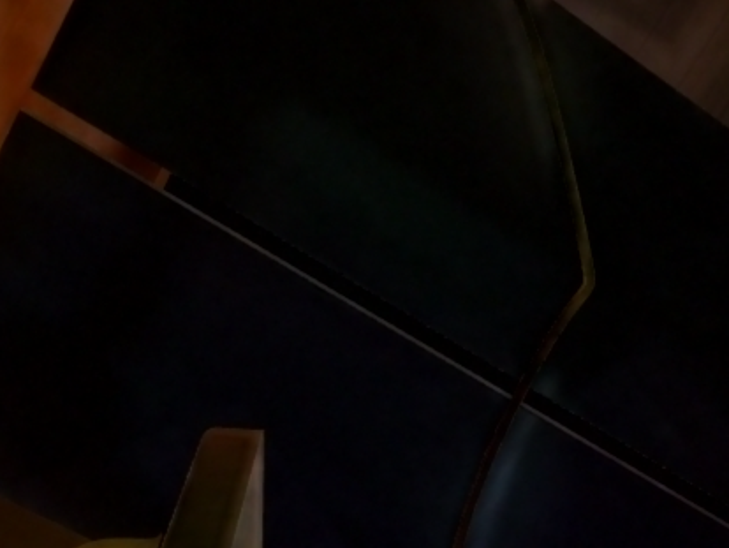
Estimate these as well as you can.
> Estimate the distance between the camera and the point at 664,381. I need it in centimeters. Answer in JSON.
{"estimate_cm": 70.2}
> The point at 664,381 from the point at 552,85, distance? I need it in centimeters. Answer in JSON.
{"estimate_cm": 19.9}
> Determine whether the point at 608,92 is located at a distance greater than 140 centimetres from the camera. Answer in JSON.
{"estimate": false}
